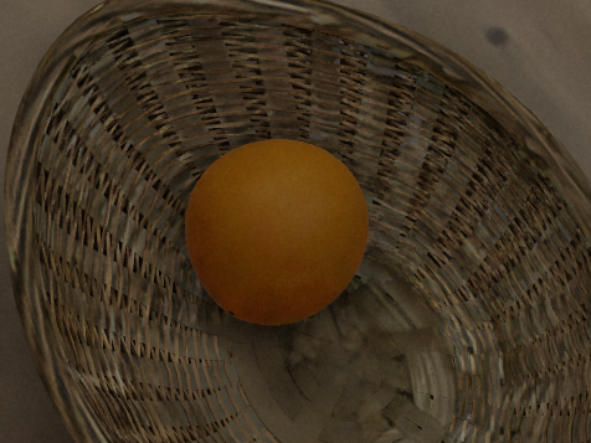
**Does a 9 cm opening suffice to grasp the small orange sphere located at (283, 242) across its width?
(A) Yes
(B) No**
(A)

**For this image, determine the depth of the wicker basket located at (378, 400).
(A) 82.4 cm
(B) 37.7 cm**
(A)

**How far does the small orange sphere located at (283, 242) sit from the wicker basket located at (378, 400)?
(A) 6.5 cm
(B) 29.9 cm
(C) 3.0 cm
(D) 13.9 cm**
(A)

